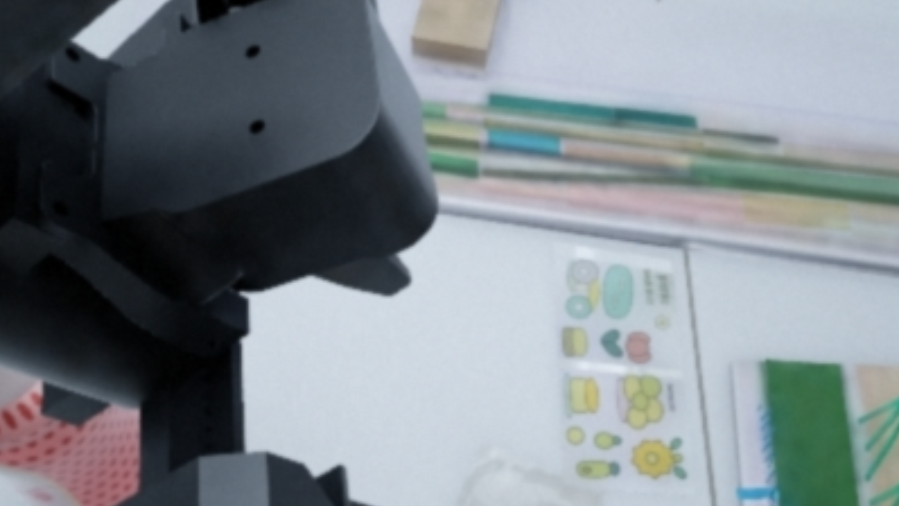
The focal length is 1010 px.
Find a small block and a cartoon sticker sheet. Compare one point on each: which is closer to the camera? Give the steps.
Small block: pixel (455, 21), depth ≈ 62.2 cm
Cartoon sticker sheet: pixel (601, 342), depth ≈ 55.2 cm
Compare the depths: 55.2 < 62.2
Answer: cartoon sticker sheet
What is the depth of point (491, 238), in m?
0.58
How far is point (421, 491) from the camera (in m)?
0.52
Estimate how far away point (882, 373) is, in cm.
53.8
